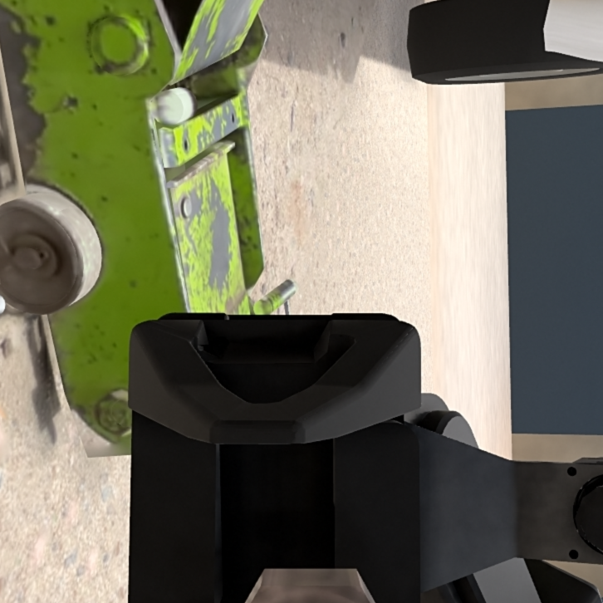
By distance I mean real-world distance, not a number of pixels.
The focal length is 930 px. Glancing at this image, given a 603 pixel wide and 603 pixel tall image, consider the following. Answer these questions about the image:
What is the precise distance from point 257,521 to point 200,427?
0.094 m

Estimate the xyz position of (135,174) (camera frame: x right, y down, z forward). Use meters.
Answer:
(-0.127, -0.098, 0.716)

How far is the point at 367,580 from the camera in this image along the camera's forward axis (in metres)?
0.218

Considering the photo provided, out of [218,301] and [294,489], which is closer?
[294,489]

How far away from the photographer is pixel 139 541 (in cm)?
22.0

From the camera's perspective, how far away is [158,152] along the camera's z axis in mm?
708

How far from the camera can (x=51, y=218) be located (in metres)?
0.703

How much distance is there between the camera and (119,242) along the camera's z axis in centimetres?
73.7

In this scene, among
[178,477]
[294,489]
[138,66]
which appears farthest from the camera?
[138,66]

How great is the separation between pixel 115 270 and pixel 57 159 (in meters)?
0.096

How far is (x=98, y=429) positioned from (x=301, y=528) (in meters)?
0.582

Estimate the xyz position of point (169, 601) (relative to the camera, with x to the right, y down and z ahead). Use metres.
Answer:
(-0.031, 0.070, 0.218)

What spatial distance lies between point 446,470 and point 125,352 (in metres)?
0.550

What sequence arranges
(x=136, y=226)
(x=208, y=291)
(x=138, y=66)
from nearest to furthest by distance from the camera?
(x=138, y=66) → (x=136, y=226) → (x=208, y=291)

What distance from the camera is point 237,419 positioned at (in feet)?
0.491

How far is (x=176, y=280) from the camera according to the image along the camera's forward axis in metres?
0.735

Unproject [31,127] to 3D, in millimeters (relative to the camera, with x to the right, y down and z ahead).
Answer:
(-209, -135, 726)

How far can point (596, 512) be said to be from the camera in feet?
0.745

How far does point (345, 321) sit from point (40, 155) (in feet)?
1.871

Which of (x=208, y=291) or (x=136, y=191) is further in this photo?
(x=208, y=291)

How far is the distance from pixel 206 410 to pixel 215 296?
2.113 feet

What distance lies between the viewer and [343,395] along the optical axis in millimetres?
169
